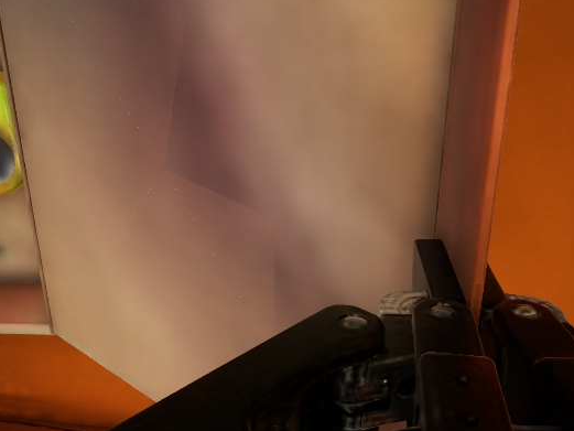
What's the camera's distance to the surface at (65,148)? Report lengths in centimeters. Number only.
29.3

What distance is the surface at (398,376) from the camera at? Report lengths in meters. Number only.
0.115

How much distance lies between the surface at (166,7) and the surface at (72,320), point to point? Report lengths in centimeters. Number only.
19.7

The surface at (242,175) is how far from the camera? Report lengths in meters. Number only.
0.216

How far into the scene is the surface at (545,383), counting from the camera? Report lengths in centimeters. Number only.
9.7

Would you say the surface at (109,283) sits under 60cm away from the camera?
Yes

